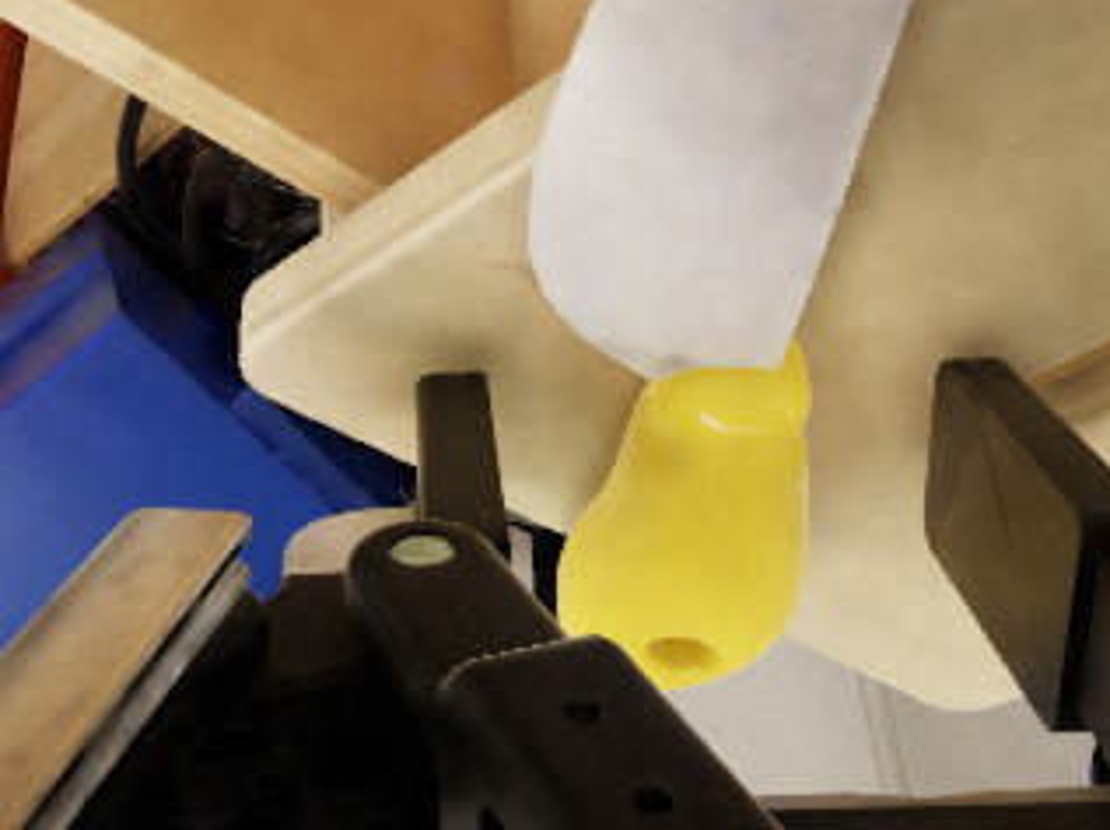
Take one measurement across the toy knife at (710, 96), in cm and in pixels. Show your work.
Real span ≈ 2.5 cm
Edge pixels: (567, 60), (864, 135)
Span in the image = sqrt((864 - 567)^2 + (135 - 60)^2) = 306 px
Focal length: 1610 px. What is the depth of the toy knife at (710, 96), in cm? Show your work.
Depth = focal length * real span / span in the image = 1610 * 2.5 / 306 = 13.2 cm
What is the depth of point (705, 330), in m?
0.15
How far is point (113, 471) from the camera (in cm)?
46.5
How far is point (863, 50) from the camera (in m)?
0.12
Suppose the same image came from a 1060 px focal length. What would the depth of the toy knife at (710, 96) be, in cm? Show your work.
Depth = focal length * real span / span in the image = 1060 * 2.5 / 306 = 8.7 cm
